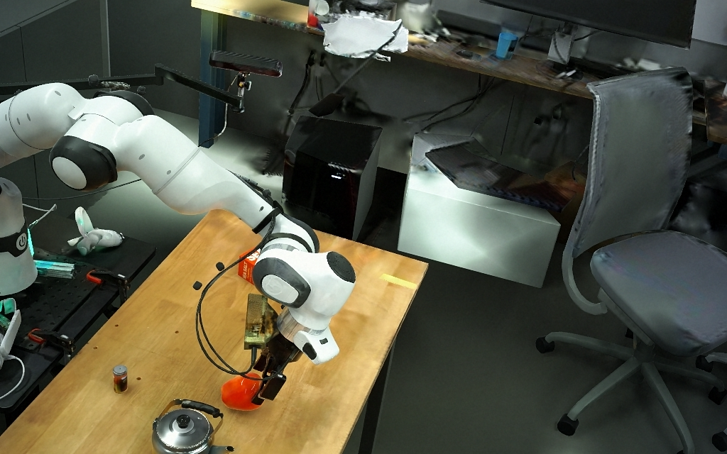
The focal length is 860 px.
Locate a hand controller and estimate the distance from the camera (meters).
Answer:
[95, 234], 2.049 meters

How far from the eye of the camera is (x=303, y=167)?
3423 millimetres

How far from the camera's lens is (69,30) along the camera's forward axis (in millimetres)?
3074

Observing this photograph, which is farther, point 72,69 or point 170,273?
point 72,69

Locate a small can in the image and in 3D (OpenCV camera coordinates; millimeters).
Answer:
[122,379], at (-476, 302, 1696)

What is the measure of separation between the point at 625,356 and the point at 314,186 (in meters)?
1.346

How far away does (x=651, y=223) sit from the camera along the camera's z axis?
9.817 ft

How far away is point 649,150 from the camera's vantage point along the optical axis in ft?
9.155

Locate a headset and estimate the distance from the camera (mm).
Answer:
(5,342), 1687 mm

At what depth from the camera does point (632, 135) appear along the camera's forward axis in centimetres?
271.3

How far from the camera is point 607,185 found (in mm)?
2667

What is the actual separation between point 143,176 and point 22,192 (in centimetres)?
182.7

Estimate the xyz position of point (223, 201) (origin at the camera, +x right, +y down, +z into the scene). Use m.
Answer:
(-0.252, -0.047, 1.542)

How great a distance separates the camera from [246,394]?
1.676m

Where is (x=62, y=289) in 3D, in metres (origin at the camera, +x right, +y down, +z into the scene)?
(-0.678, 0.142, 1.936)

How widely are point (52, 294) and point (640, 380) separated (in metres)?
1.990

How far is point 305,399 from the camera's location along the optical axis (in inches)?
69.58

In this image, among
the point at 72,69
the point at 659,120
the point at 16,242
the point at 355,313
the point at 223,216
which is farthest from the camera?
the point at 72,69

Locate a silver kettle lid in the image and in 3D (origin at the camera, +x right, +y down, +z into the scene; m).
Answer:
(178, 421), at (-0.334, 0.352, 1.550)

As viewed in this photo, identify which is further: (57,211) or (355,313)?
(57,211)

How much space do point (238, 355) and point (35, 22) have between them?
64.43 inches
